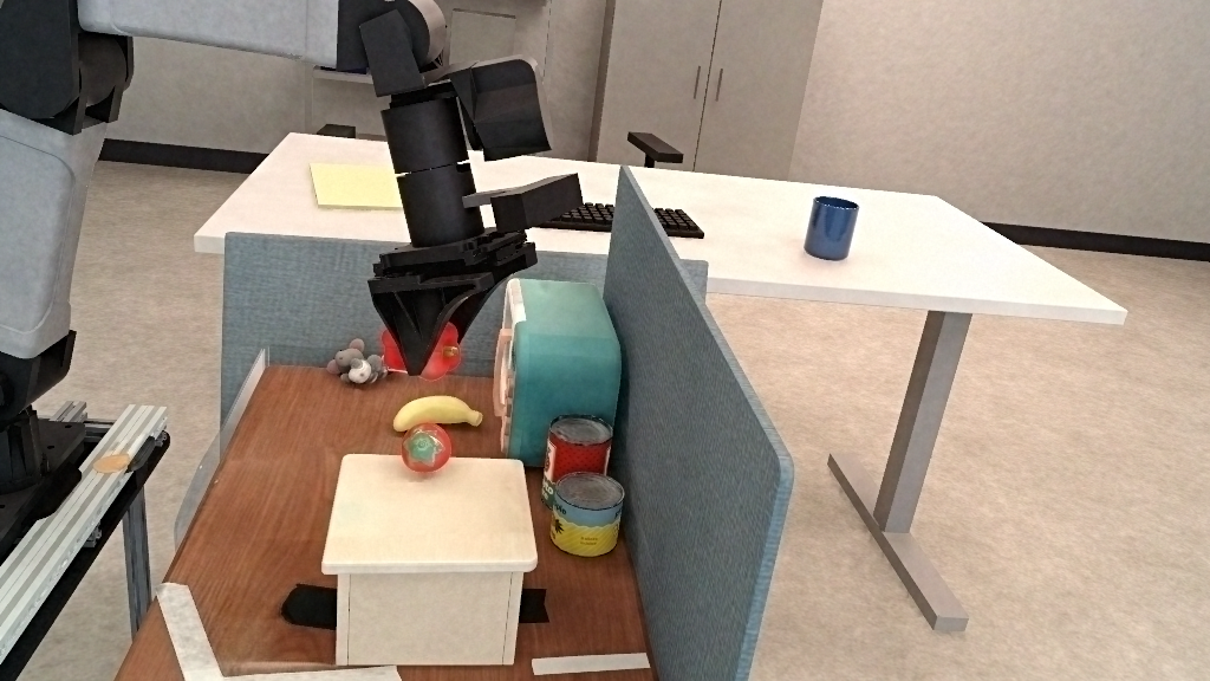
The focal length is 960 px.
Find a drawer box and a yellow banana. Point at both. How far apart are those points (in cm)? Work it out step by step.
Drawer box: at (449, 600), depth ~ 70.3 cm
Yellow banana: at (407, 416), depth ~ 103.8 cm
Difference in the image plane ~ 14.8 cm
Depth difference = 103.8 - 70.3 = 33.5 cm
Total distance = sqrt(difference in the image plane**2 + depth difference**2) = sqrt(14.8**2 + 33.5**2) = 36.6 cm
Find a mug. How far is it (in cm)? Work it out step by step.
Location: (828, 213)
Edge pixels: (808, 223), (853, 233)
Size in pixels = sqrt((853 - 808)**2 + (233 - 223)**2) = 46 px
Real size ~ 7.8 cm
Depth = focal length * real size / size in pixels = 960 * 7.8 / 46 = 162.8 cm
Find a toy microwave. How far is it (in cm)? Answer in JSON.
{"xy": [545, 360], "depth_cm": 94.5}
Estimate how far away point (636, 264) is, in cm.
96.9
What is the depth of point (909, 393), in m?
2.09
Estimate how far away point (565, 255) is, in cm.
124.6
